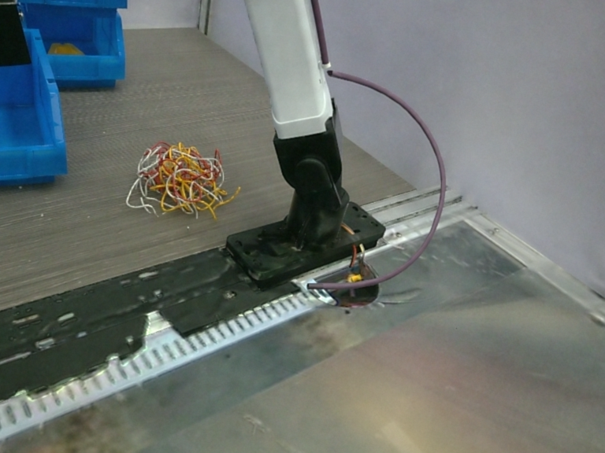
[request] Taking 0.4 m as the threshold, is the point at (604,243) beyond it from the camera?
[reply] yes
[request] Taking 0.3 m as the threshold, is the point at (274,177) beyond it from the camera?
[reply] yes
[request] Taking 0.3 m as the threshold, is the point at (473,400) beyond it from the camera?
[reply] yes
[request] Taking 2 m as the threshold, is the point at (179,138) beyond it from the camera?
[reply] no
